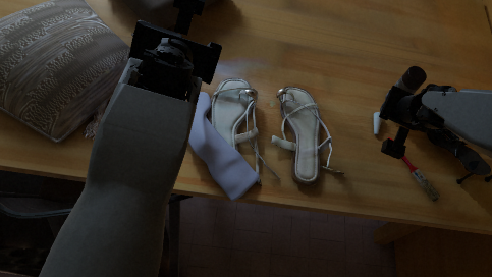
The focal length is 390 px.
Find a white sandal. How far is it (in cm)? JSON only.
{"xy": [290, 100], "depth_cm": 91.3}
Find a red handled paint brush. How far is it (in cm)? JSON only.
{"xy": [424, 181], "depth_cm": 91.8}
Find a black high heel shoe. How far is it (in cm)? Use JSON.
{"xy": [459, 151], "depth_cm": 92.5}
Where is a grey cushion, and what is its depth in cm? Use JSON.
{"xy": [23, 61], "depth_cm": 76.9}
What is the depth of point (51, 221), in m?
1.180
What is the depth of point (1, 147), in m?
0.762
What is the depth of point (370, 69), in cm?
106.1
